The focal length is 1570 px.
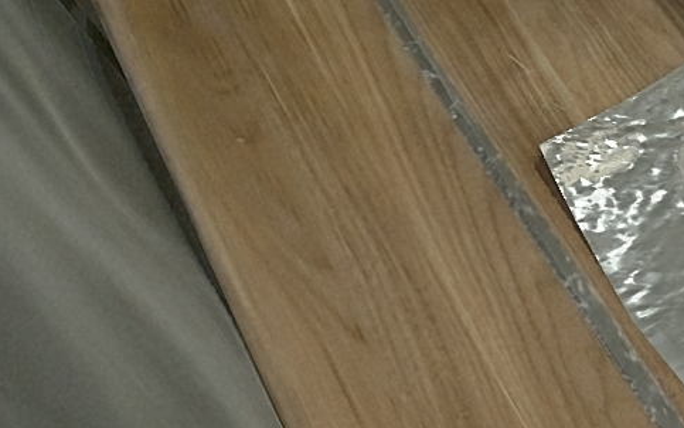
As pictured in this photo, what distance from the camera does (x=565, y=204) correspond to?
1309mm

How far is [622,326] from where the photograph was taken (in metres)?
1.232

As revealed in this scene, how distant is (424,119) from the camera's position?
1404 millimetres

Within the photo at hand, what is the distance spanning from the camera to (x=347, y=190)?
54.67 inches

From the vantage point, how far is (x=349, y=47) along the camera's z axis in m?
1.477

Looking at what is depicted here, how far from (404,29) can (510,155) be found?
0.188m

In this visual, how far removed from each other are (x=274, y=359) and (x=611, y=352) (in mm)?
285

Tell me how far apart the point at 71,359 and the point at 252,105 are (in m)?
0.831

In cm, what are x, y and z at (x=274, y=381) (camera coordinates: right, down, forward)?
(-5.6, 13.9, 130.7)

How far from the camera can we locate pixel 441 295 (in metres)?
1.301

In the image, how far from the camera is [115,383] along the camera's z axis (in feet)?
2.361

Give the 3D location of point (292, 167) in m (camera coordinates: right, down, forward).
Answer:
(-0.044, -0.041, 1.422)

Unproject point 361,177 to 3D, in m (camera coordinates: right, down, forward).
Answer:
(0.018, -0.032, 1.391)

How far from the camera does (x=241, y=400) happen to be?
3.557 feet

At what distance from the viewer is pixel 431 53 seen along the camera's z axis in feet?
4.731
